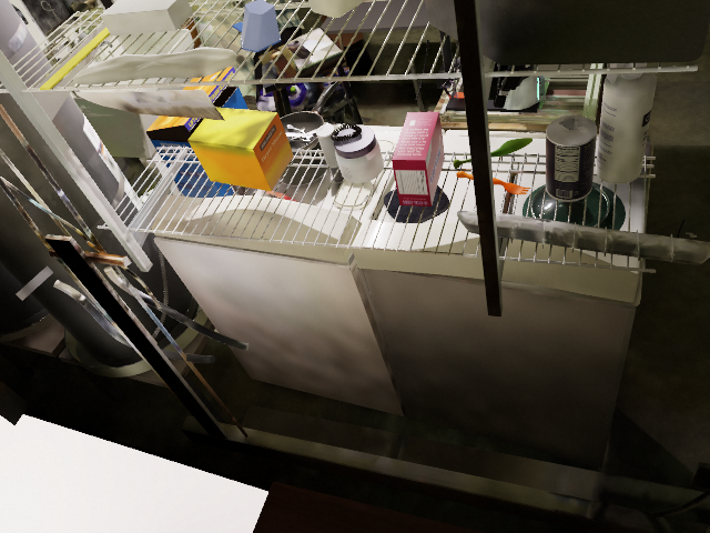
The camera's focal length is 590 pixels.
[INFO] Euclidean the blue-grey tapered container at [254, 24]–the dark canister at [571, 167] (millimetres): 597
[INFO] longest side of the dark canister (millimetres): 158
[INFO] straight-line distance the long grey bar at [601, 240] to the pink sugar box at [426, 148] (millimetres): 356
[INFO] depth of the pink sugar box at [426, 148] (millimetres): 1124
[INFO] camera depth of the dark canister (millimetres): 1050
